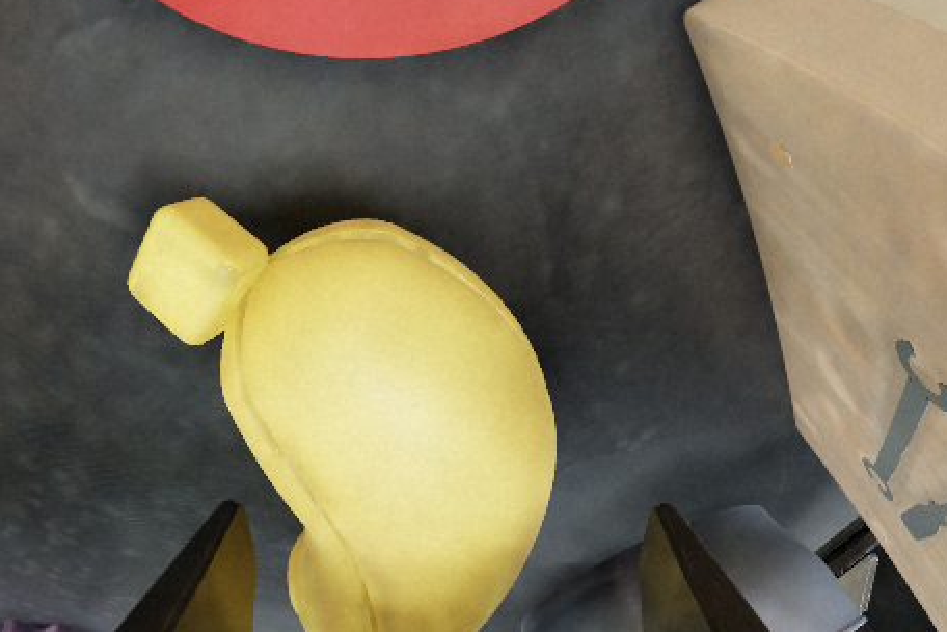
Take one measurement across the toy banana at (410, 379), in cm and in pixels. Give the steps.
True size ≈ 2.8 cm
Edges: (256, 459), (519, 323)
Size in pixels = √((519 − 256)² + (459 − 323)²) = 296 px
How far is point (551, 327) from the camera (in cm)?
8.8
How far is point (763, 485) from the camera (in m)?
0.163
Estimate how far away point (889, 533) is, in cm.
9.6
